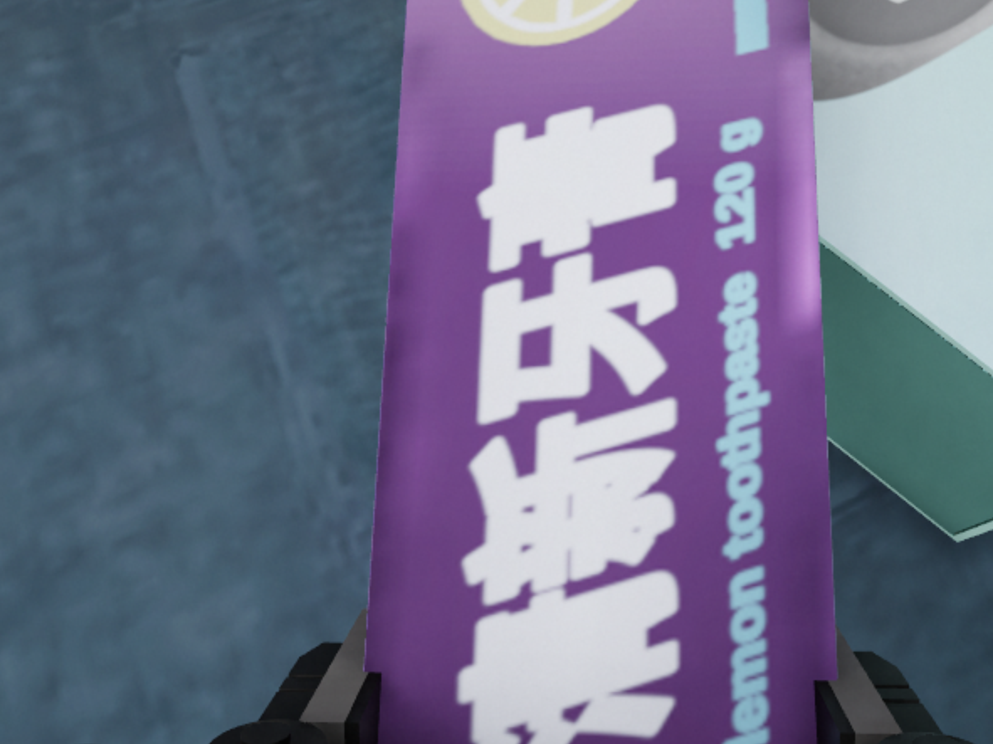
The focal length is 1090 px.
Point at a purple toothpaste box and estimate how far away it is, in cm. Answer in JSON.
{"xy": [572, 669], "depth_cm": 12.8}
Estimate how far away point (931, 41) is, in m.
0.213
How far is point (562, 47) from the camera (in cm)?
15.1
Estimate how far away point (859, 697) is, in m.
0.122
